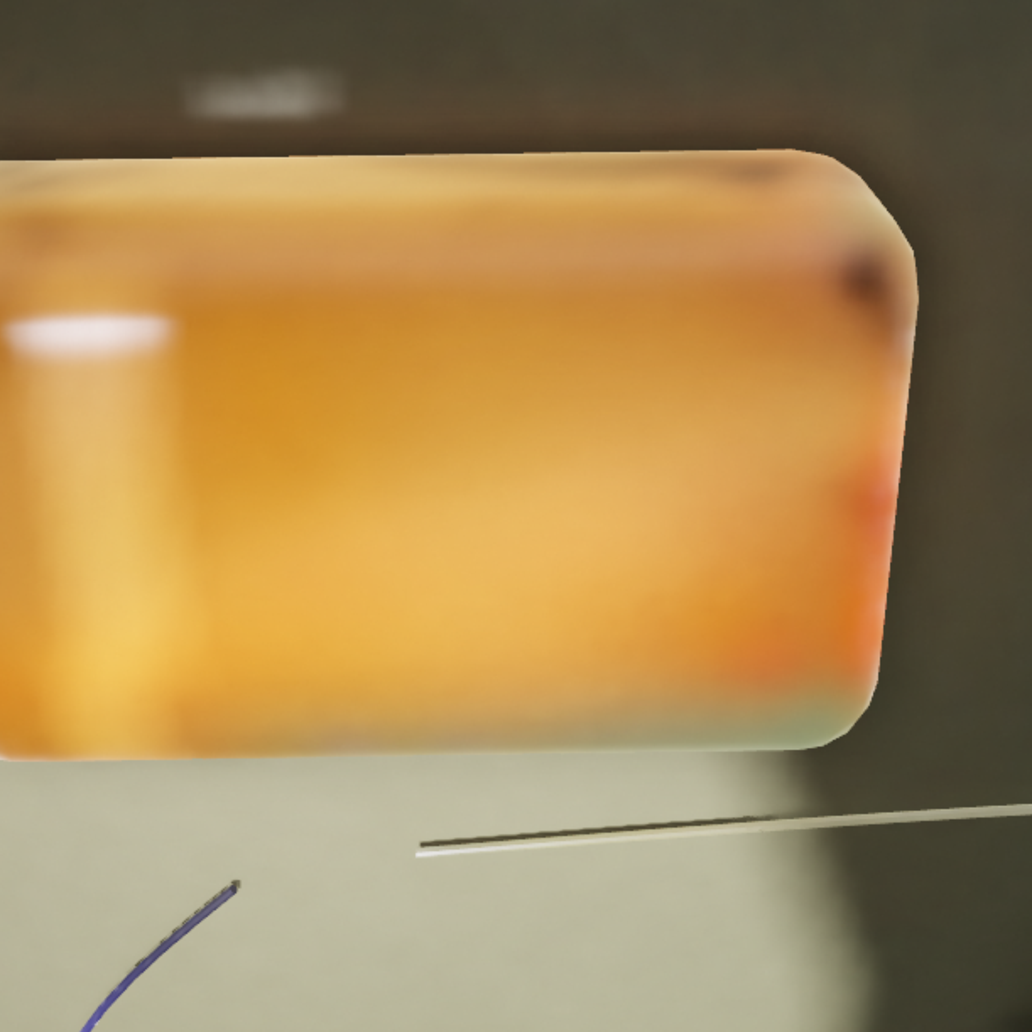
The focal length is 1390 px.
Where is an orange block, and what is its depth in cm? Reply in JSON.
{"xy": [671, 488], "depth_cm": 8.5}
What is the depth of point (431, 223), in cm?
8.1
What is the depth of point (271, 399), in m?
0.082
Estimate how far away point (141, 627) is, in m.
0.089
